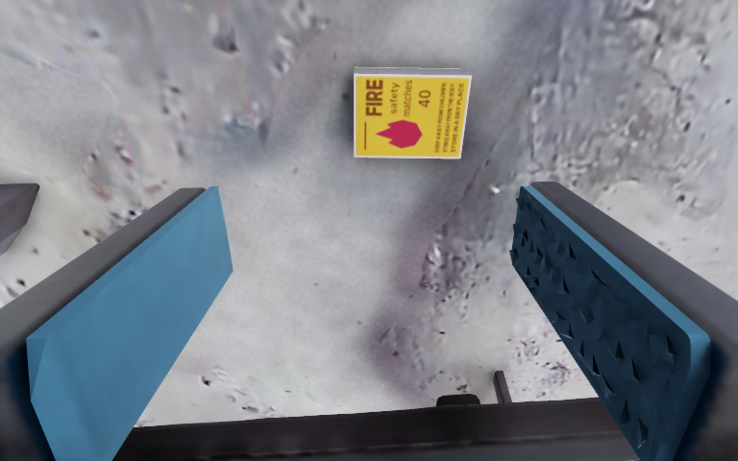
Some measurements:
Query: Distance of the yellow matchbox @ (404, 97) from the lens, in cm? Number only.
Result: 17.9
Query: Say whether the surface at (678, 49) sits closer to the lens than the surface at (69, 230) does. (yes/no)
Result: Yes.
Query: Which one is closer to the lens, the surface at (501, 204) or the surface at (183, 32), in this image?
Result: surface at (183, 32)
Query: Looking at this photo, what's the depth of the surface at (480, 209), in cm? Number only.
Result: 22.7
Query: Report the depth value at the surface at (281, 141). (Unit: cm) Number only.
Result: 20.6
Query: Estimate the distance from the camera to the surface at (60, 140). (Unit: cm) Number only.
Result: 20.5
